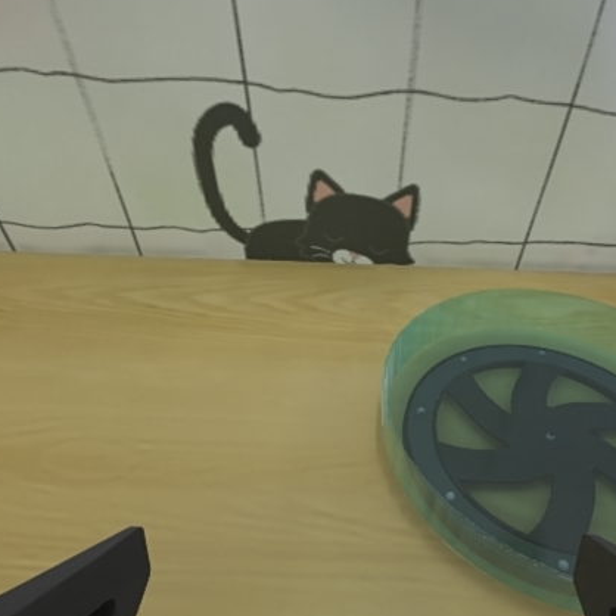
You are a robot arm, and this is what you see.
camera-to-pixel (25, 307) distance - 38.8 cm
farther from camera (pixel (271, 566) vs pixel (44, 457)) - pixel (44, 457)
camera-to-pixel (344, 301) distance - 38.1 cm
